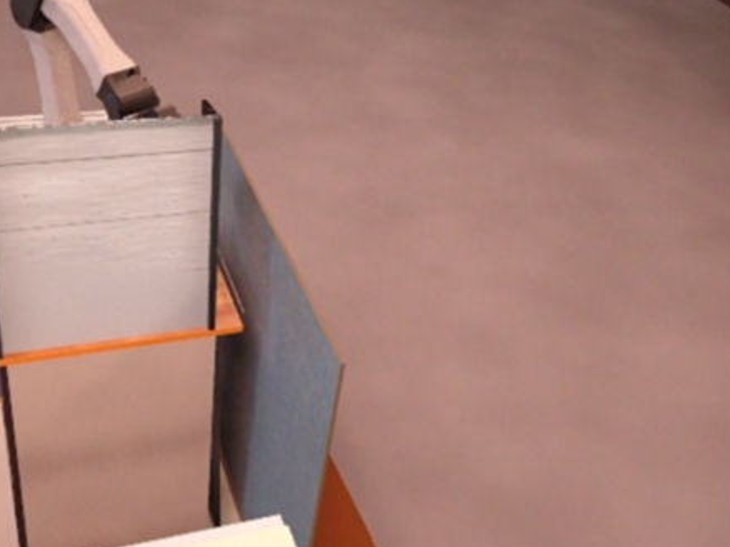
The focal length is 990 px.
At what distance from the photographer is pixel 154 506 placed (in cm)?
183.0

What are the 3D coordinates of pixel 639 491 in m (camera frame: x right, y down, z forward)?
(0.591, 0.469, 2.166)

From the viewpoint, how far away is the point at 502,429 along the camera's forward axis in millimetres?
2265

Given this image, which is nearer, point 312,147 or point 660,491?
point 660,491

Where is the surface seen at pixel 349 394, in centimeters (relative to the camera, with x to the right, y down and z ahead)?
(-3.7, 27.8, 229.4)

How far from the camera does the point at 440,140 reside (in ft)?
10.953

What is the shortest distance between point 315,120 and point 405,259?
0.806 meters

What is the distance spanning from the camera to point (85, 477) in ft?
5.654

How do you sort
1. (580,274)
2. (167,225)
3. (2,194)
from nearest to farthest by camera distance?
(2,194) < (167,225) < (580,274)

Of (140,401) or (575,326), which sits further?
(575,326)

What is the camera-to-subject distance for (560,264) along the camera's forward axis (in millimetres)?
2832

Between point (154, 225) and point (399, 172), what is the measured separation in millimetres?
1730

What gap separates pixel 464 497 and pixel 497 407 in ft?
0.980

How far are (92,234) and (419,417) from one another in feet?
3.415

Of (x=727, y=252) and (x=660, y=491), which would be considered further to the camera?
(x=727, y=252)

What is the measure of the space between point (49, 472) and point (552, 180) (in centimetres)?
200.9

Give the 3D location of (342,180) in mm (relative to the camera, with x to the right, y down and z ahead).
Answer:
(-69, -285, 3053)

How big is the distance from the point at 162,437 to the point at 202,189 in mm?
502

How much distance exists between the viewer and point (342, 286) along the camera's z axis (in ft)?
8.607

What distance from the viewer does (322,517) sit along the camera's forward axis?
67.47 inches

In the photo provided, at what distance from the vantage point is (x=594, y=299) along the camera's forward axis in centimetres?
271.5

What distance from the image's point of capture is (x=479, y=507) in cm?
207.1

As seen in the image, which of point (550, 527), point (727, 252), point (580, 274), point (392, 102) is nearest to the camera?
point (550, 527)
